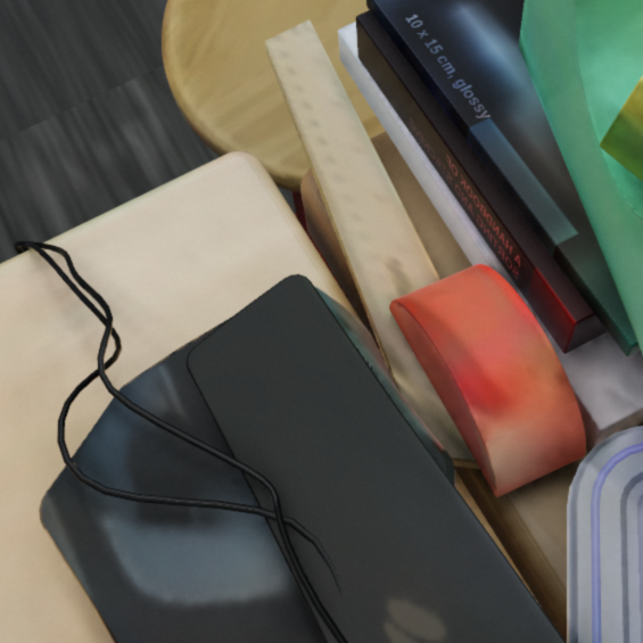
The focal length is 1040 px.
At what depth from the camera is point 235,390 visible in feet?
1.072

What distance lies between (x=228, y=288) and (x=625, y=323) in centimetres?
15.6

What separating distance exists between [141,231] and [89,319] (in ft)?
0.141

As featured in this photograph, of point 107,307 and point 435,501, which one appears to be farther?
point 107,307

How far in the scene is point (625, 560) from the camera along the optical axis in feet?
0.965

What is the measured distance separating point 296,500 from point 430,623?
0.053 meters

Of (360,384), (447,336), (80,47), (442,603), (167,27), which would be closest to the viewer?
(442,603)

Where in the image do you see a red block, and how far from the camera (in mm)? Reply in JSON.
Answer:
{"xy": [510, 369], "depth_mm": 340}

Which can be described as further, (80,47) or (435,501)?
(80,47)

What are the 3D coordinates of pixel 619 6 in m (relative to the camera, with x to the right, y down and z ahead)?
(0.090, -0.095, 0.314)

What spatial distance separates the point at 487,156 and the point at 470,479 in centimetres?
11.8

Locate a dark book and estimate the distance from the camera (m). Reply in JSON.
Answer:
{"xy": [446, 154], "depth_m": 0.383}

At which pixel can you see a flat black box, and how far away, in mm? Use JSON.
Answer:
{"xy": [431, 16], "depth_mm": 393}

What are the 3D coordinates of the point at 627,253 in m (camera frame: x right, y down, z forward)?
(0.093, -0.021, 0.318)

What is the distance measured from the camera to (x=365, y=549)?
0.971 ft

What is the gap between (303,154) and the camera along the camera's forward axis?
32.00 inches

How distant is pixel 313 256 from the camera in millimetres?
415

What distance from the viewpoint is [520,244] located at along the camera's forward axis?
0.358 meters

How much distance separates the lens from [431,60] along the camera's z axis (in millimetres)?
384

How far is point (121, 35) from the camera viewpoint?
176.7cm
